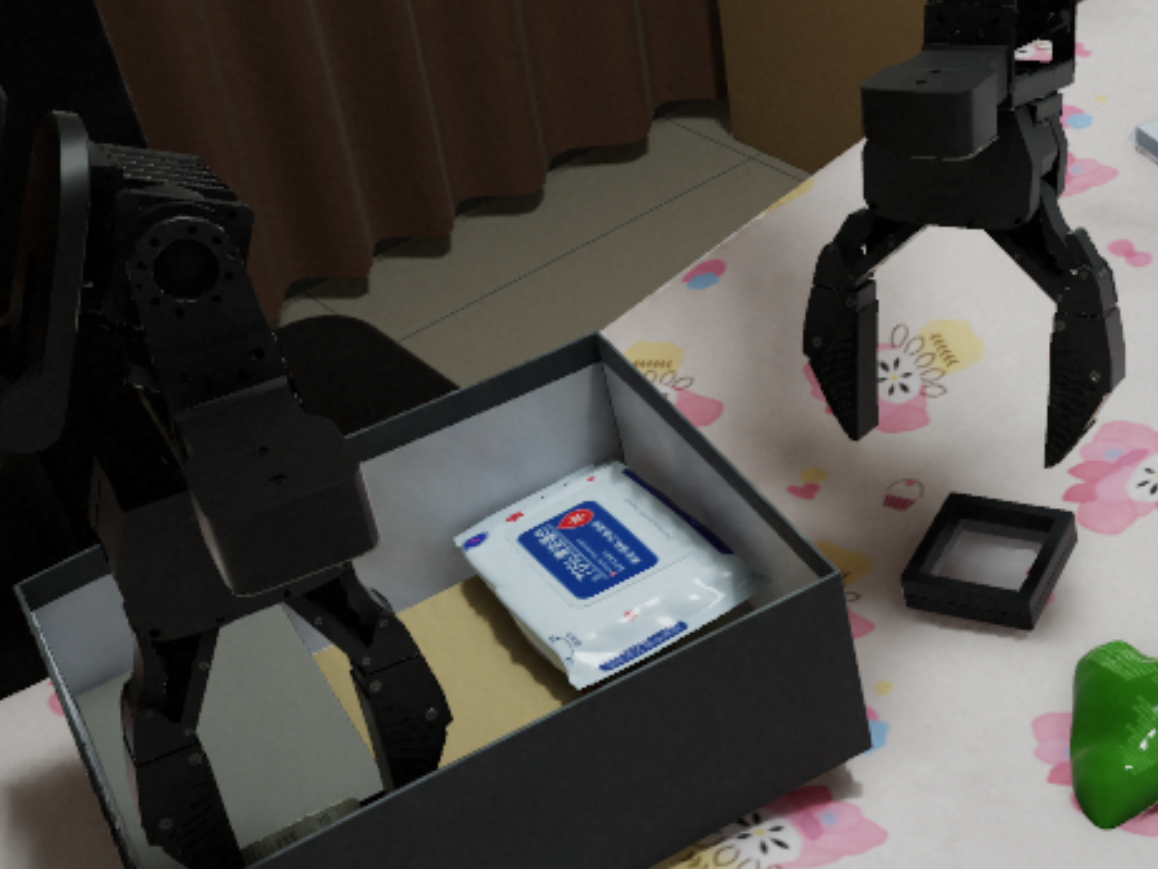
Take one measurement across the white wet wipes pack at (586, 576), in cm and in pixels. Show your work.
Physical size ≈ 10.0 cm
Edge pixels: (516, 619), (689, 515)
Size in the image = sqrt((689 - 516)^2 + (619 - 515)^2) = 202 px
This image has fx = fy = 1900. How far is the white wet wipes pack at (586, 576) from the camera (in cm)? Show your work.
Distance from the camera = focal length * physical size / size in the image = 1900 * 10.0 / 202 = 94.1 cm
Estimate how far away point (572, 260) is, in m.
2.42
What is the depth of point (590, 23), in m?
2.48
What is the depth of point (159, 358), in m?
0.60
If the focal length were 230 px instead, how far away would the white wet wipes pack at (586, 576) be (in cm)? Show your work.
Distance from the camera = focal length * physical size / size in the image = 230 * 10.0 / 202 = 11.4 cm
